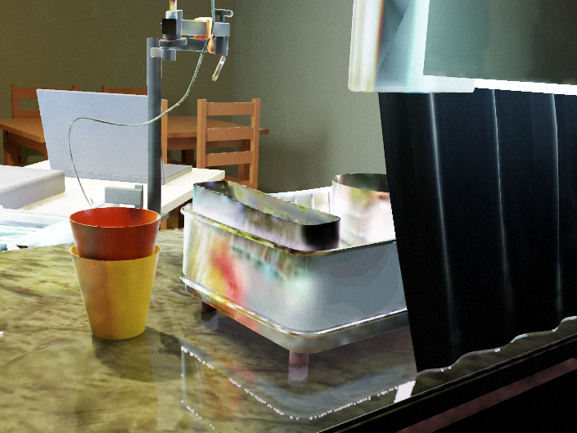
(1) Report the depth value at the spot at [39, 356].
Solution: 64.2 centimeters
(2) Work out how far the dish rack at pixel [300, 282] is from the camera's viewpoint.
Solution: 61.3 centimeters
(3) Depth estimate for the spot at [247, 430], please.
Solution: 53.3 centimeters
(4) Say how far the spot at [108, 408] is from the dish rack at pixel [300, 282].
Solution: 18.9 centimeters
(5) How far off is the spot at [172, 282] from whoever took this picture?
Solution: 86.4 centimeters
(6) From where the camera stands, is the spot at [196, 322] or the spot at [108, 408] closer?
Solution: The spot at [108, 408]
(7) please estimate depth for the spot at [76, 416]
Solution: 54.2 centimeters
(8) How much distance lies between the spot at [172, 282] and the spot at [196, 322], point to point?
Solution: 13.6 centimeters
